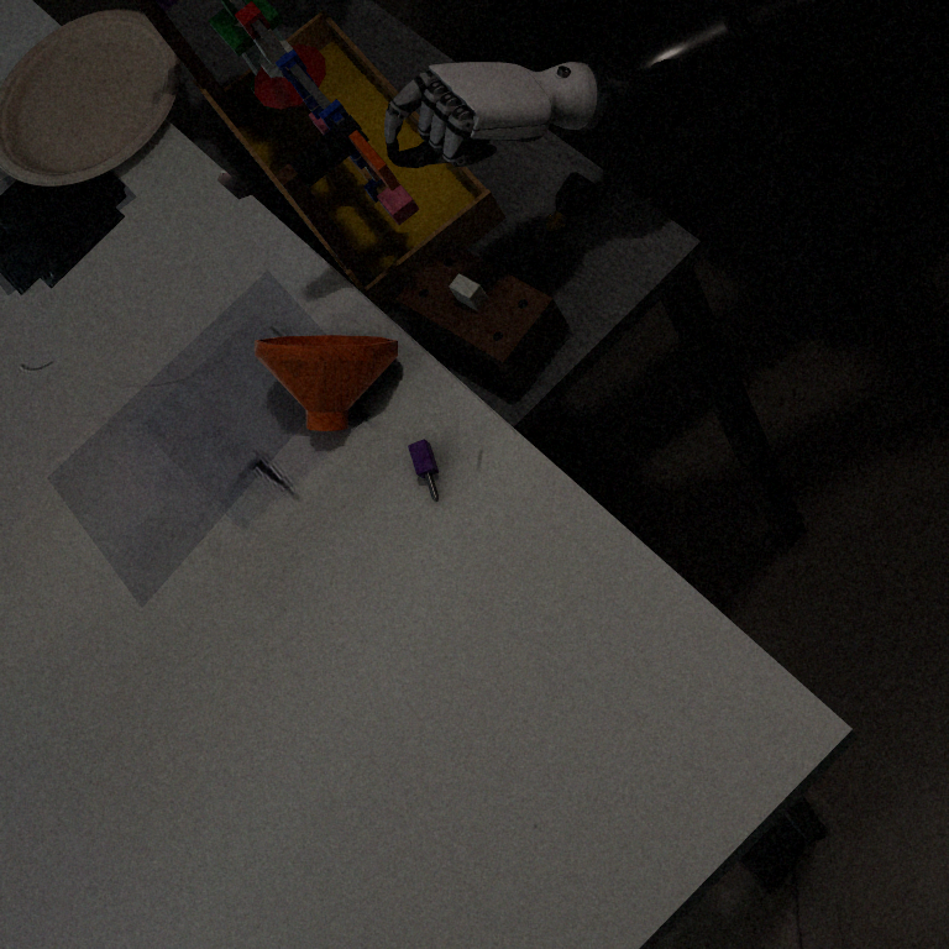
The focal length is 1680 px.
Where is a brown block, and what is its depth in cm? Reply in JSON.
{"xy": [504, 319], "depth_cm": 145.3}
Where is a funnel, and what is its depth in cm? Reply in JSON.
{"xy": [333, 387], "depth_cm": 141.0}
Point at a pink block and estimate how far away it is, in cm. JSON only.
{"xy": [405, 204], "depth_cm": 148.5}
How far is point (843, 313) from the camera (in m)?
2.092
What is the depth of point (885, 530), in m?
2.045
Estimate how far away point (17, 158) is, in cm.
172.0
